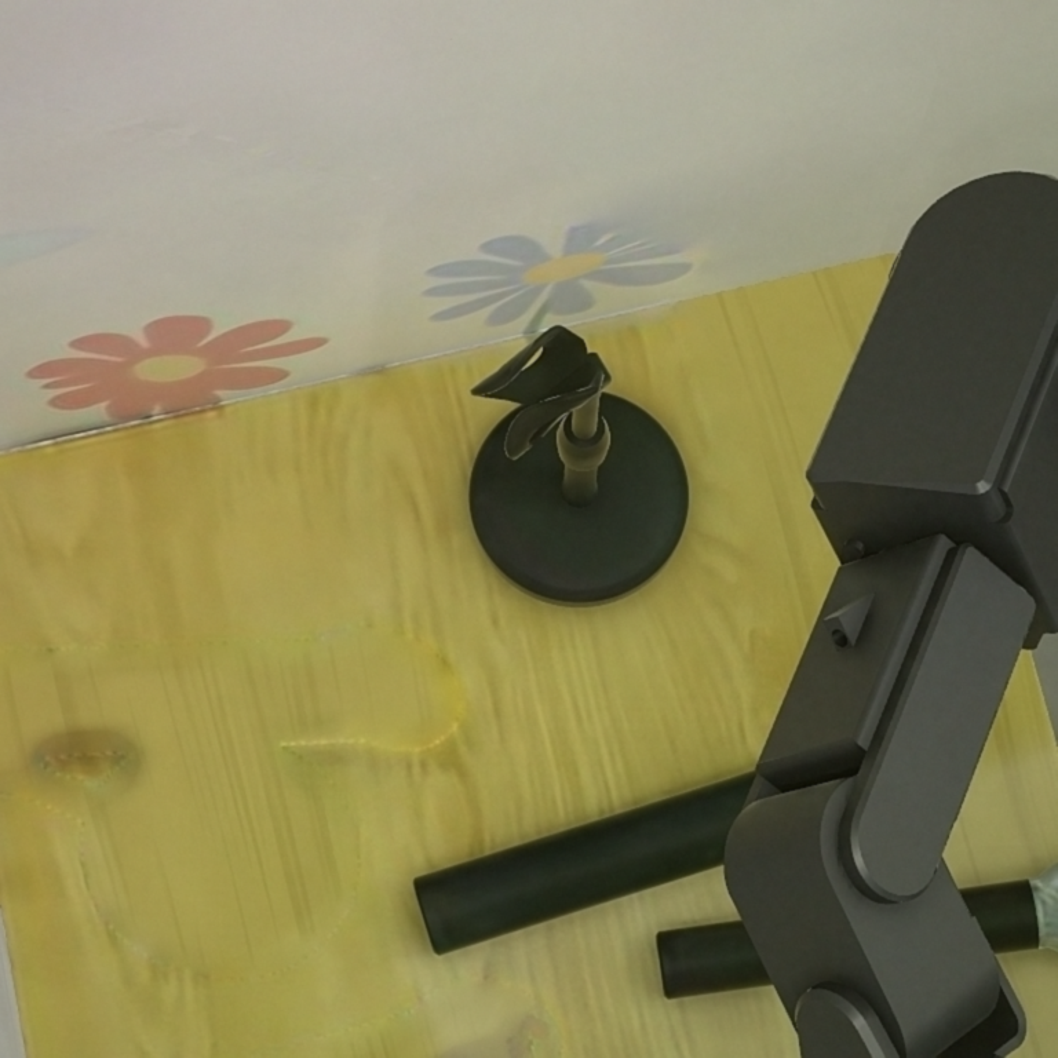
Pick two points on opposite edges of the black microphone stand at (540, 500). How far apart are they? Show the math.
Actual span ≈ 10.9 cm
Edge pixels: (480, 548), (651, 415)
Span in pixels = √((651 - 480)² + (548 - 415)²) = 217 px
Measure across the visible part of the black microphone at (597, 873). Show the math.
Actual span ≈ 3.9 cm
Edge pixels: (582, 824), (607, 902)
Span in pixels = √((607 - 582)² + (902 - 824)²) = 82 px
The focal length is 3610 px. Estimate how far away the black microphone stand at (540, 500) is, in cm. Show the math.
Depth = focal length · actual span / span in pixels = 3610 · 10.9 / 217 = 181.3 cm
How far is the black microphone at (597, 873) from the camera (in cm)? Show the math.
Depth = focal length · actual span / span in pixels = 3610 · 3.9 / 82 = 171.7 cm
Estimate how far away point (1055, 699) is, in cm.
254.0
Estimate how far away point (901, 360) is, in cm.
143.1
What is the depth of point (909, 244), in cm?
147.0
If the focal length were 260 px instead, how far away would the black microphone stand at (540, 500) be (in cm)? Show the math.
Depth = focal length · actual span / span in pixels = 260 · 10.9 / 217 = 13.1 cm
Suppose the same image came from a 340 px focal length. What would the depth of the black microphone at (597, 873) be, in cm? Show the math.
Depth = focal length · actual span / span in pixels = 340 · 3.9 / 82 = 16.2 cm
